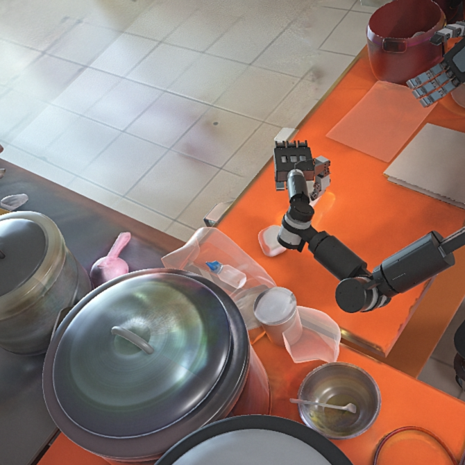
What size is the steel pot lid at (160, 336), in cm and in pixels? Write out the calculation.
Real span ≈ 41.5 cm
Edge pixels: (74, 423), (209, 288)
Span in pixels = √((209 − 74)² + (423 − 288)²) = 191 px
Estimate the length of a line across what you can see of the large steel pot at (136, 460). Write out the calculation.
Real span ≈ 46.8 cm
Edge pixels: (53, 420), (243, 318)
Span in pixels = √((243 − 53)² + (420 − 318)²) = 216 px
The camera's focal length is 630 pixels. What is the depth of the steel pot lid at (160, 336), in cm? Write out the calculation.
Depth = focal length × real span / span in pixels = 630 × 41.5 / 191 = 136.9 cm
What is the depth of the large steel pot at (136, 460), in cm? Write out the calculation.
Depth = focal length × real span / span in pixels = 630 × 46.8 / 216 = 136.5 cm
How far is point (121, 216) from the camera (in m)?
2.128
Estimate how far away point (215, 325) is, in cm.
138.2
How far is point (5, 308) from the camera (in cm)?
164.4
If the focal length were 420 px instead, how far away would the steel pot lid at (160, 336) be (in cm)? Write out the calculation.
Depth = focal length × real span / span in pixels = 420 × 41.5 / 191 = 91.3 cm
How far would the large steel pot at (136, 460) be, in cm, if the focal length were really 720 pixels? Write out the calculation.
Depth = focal length × real span / span in pixels = 720 × 46.8 / 216 = 156.0 cm
